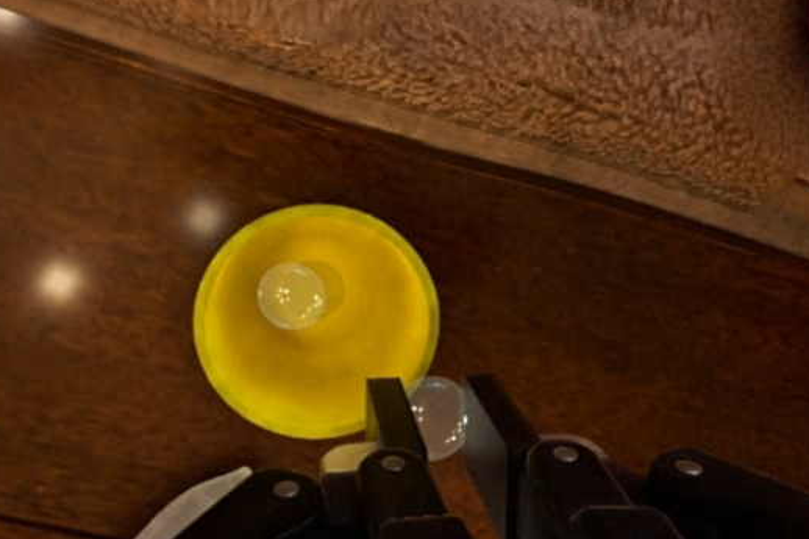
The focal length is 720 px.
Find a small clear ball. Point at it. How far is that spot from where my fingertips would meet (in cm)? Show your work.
Where the fingertips would meet: at (428, 414), depth ≈ 16.9 cm
Small clear ball: at (305, 300), depth ≈ 19.9 cm
Ahead = object depth - fingertip depth = 19.9 - 16.9 = 3.0 cm
Right of the fingertips ≈ -3.0 cm
Down from the fingertips ≈ -2.6 cm
Total distance = √(ahead² + right² + down²) = √(3.0² + (-3.0)² + (-2.6)²) = 5.0 cm
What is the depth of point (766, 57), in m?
0.19
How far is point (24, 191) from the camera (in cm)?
19.9
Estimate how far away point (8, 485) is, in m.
0.22
